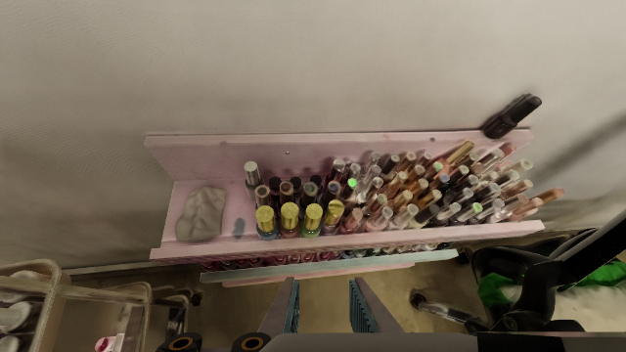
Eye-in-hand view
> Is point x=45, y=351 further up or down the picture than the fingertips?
down
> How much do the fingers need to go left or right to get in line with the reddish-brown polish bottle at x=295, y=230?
left: 2.8 cm
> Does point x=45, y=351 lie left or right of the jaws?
left
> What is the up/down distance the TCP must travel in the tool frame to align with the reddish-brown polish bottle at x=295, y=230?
up: 1.2 cm
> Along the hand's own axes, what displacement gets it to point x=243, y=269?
left: 14.7 cm / down: 9.5 cm / forward: 35.2 cm
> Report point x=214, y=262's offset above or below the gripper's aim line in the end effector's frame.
down: 7.7 cm
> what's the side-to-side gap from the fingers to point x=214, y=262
left: 19.8 cm
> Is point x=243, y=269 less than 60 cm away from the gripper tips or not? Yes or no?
yes
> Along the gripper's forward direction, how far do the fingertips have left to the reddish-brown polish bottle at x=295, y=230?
approx. 17.0 cm
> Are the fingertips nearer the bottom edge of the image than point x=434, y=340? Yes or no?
no
